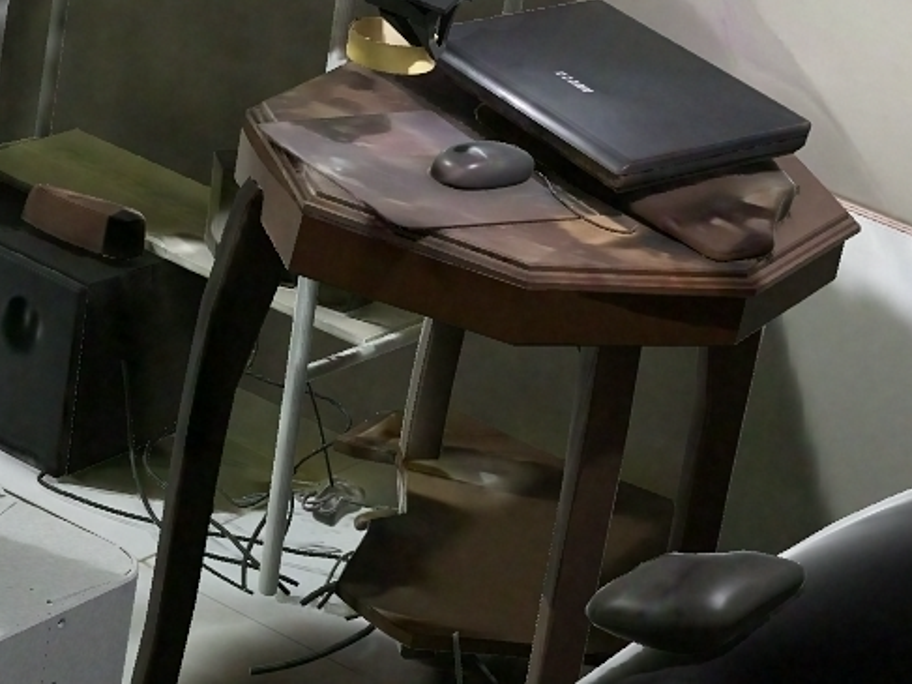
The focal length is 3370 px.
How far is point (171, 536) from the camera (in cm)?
318.9
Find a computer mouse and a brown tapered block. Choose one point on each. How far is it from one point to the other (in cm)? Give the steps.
Computer mouse: pixel (491, 162), depth ≈ 302.2 cm
Brown tapered block: pixel (81, 225), depth ≈ 371.2 cm
Difference across the image ≈ 43.7 cm
Depth difference = 371.2 − 302.2 = 69.0 cm
Distance = √(difference across the image² + depth difference²) = √(43.7² + 69.0²) = 81.7 cm
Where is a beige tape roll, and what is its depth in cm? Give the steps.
Location: (381, 44)
Edge pixels: (348, 37), (426, 53)
Span in pixels = √((426 − 348)² + (53 − 37)²) = 80 px
Real span ≈ 7.4 cm
Distance = focal length × real span ÷ span in pixels = 3370 × 7.4 ÷ 80 = 311.7 cm
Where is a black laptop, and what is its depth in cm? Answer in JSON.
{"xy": [622, 128], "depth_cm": 307.0}
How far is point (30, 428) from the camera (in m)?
3.714
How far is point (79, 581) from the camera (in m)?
2.980
